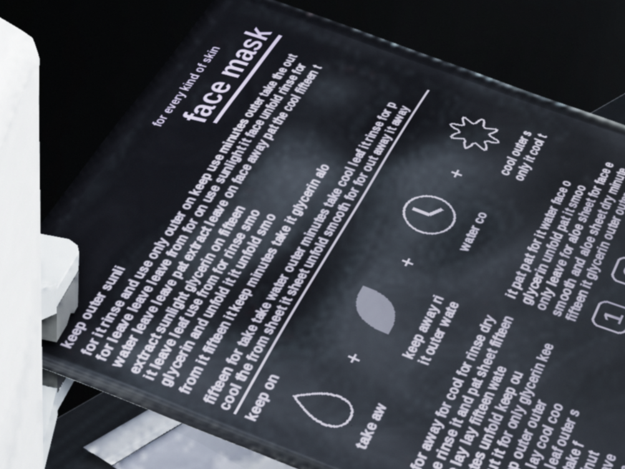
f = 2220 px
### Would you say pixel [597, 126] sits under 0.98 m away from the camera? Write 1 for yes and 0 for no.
1

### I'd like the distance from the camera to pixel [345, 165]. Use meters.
0.521

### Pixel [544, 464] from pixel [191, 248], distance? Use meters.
0.095

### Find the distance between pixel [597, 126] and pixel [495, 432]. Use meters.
0.109

